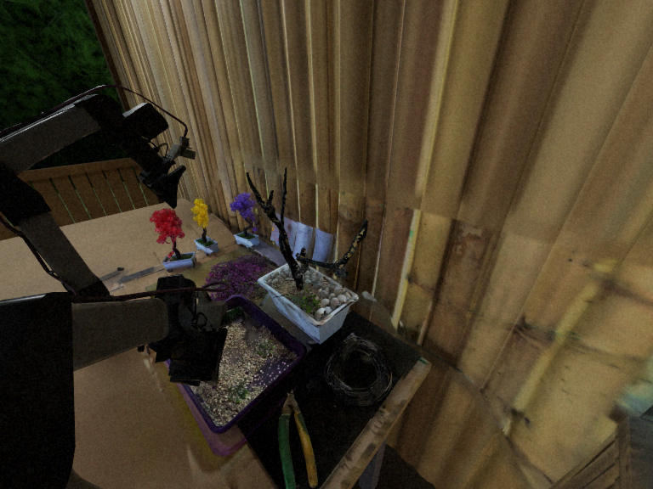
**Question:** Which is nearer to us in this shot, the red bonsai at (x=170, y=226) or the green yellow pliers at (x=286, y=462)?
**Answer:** The green yellow pliers.

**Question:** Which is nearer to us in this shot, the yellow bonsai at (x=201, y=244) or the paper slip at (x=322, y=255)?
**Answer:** The paper slip.

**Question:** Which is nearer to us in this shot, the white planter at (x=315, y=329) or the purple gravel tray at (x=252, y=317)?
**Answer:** The white planter.

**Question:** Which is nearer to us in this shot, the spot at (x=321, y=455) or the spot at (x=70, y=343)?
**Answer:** The spot at (x=70, y=343).

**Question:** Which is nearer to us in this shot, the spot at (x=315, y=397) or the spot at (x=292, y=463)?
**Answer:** The spot at (x=292, y=463).

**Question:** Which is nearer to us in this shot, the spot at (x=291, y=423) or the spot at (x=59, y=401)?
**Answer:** The spot at (x=59, y=401).

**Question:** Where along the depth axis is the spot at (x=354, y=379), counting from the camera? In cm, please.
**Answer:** Close to 55.7 centimetres.

